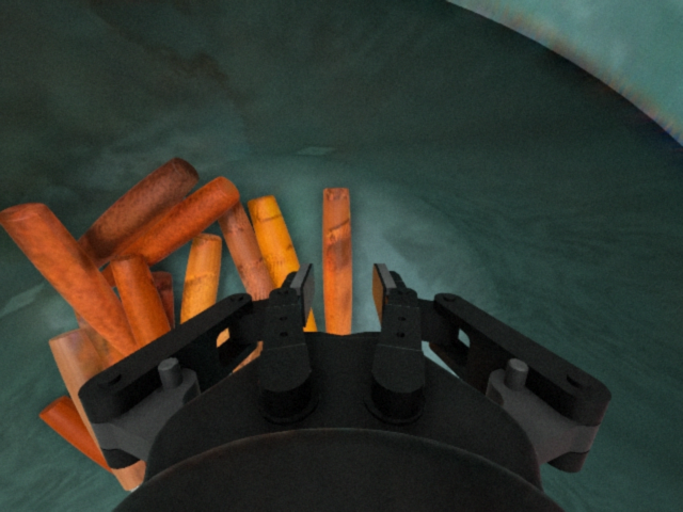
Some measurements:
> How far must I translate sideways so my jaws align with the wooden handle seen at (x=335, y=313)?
0.7 centimeters to the left.
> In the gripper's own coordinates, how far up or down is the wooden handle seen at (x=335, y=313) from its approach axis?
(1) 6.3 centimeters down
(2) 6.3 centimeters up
(1) 6.3 centimeters down
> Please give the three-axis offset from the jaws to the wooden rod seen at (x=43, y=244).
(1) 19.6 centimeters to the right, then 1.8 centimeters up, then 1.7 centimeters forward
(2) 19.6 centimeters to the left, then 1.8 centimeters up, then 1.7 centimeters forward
(2) 19.6 centimeters to the left, then 1.8 centimeters up, then 1.7 centimeters forward
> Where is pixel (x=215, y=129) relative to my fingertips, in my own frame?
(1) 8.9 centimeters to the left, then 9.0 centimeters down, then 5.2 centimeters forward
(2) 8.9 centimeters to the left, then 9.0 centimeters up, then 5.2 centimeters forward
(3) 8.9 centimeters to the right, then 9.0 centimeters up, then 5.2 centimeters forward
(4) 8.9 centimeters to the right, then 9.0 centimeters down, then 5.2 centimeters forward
(2) 8.9 centimeters to the left, then 9.0 centimeters up, then 5.2 centimeters forward
